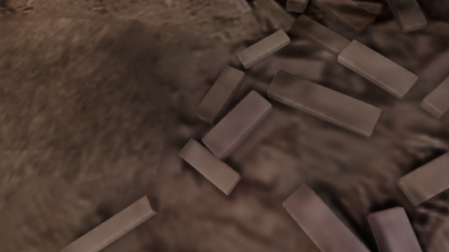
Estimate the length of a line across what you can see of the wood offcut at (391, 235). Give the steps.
Physical span ≈ 3.2 cm
Opposite edges: (376, 241), (412, 228)
Span in the image = sqrt((412 - 376)^2 + (241 - 228)^2) = 38 px
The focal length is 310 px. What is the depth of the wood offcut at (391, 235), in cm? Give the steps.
Depth = focal length * physical span / span in the image = 310 * 3.2 / 38 = 26.1 cm
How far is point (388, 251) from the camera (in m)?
0.24
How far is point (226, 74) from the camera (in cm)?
37.4
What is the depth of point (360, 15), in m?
0.38
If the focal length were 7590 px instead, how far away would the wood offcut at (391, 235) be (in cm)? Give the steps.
Depth = focal length * physical span / span in the image = 7590 * 3.2 / 38 = 639.2 cm
